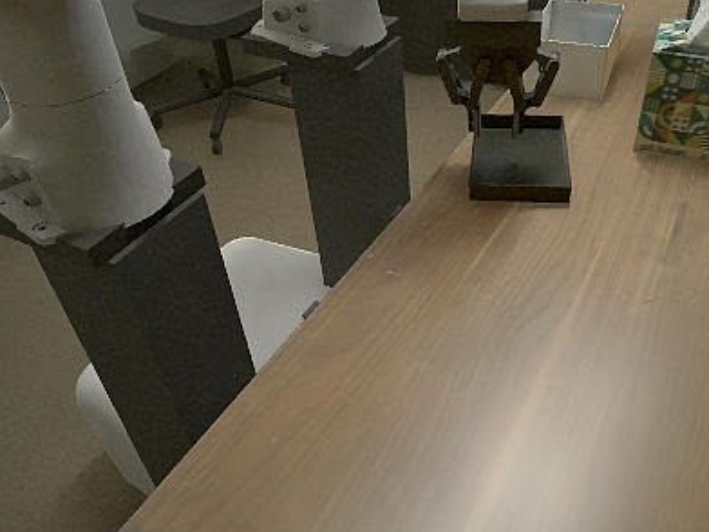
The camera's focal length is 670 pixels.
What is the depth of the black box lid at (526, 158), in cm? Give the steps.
Real span ≈ 11.7 cm
Opposite edges: (470, 158), (567, 158)
Span in the image = 567 - 470 = 97 px
Distance = focal length * real span / span in the image = 670 * 11.7 / 97 = 80.8 cm
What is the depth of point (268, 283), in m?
1.421
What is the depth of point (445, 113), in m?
2.745
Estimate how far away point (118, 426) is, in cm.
119.3
